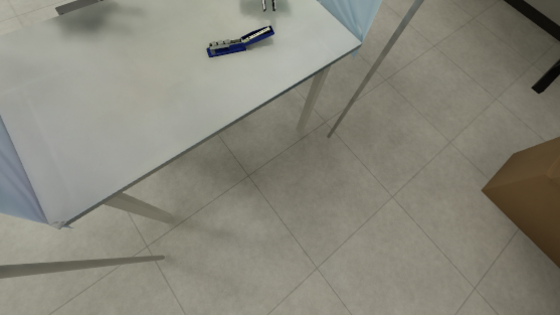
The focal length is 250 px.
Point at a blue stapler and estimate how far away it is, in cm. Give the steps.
Position in the image: (227, 48)
Edges: (207, 53), (274, 32)
Size in pixels = √((274 - 207)² + (53 - 32)²) = 70 px
Real size ≈ 22.1 cm
Depth = focal length · real size / size in pixels = 250 · 22.1 / 70 = 78.9 cm
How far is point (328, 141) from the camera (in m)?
1.548
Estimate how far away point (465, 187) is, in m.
1.530
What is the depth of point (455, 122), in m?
1.717
